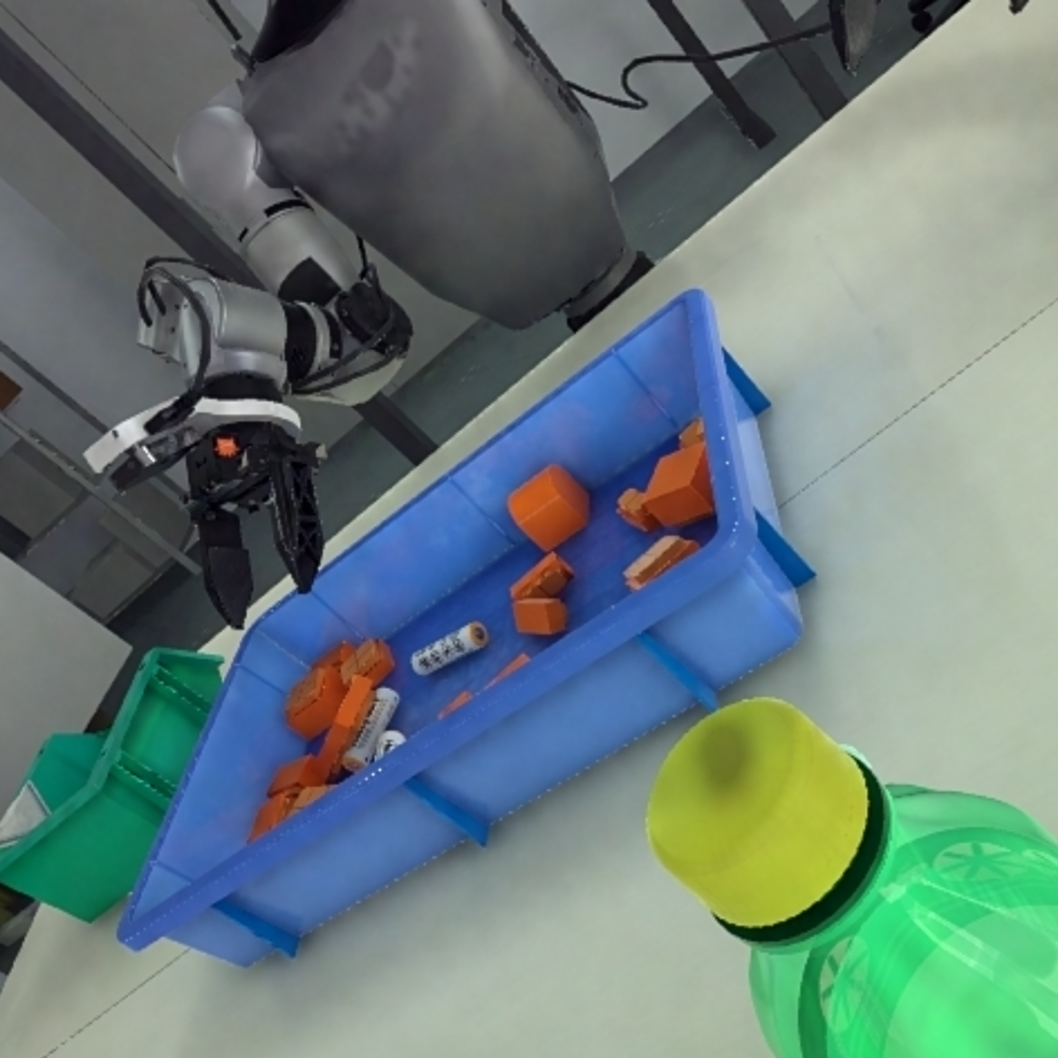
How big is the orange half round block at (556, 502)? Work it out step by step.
Actual size ≈ 4.3 cm
Opposite edges: (521, 528), (579, 486)
Apparent size = √((579 - 521)² + (528 - 486)²) = 72 px
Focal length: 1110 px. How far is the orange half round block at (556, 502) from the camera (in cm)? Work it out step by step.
Distance = focal length · actual size / apparent size = 1110 · 4.3 / 72 = 66.3 cm
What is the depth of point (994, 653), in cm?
36.8
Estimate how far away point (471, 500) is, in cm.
66.0
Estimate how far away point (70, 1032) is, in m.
0.643
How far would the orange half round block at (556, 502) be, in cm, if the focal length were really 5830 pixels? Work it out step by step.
Distance = focal length · actual size / apparent size = 5830 · 4.3 / 72 = 348.2 cm
